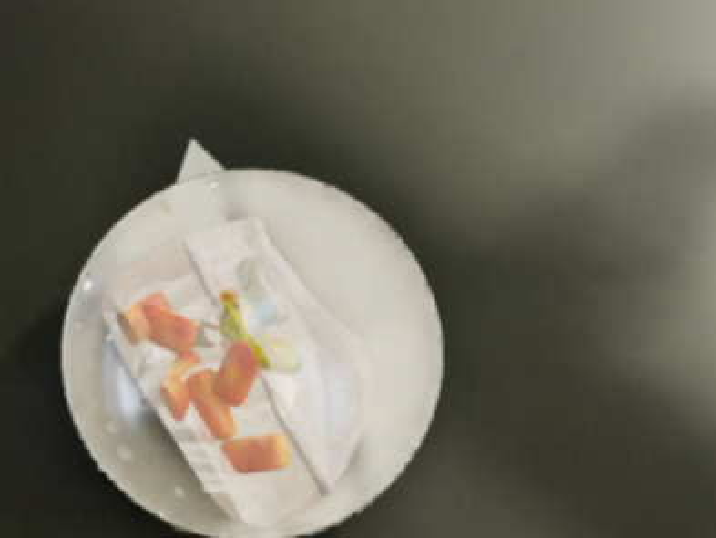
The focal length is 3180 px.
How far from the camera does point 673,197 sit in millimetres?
1092

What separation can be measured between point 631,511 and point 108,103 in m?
0.226

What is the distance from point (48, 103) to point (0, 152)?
24mm

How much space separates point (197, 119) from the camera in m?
1.091

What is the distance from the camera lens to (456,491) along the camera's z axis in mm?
1065

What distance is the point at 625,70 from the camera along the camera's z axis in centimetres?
110.2

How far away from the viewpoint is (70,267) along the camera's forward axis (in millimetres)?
1077

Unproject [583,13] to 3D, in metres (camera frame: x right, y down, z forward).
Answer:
(0.078, -0.088, 1.106)

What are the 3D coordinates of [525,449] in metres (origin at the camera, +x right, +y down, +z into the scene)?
(0.056, 0.061, 1.070)

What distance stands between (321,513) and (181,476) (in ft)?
0.165

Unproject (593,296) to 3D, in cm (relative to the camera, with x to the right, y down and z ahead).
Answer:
(8.0, 0.9, 108.3)

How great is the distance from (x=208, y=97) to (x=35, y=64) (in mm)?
61

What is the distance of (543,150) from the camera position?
3.590 feet

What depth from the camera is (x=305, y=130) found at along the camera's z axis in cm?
109.2

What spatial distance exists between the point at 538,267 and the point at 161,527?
15.6 centimetres

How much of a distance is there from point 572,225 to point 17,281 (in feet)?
0.624

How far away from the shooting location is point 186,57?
1.096 metres

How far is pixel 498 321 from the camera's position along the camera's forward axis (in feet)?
3.542
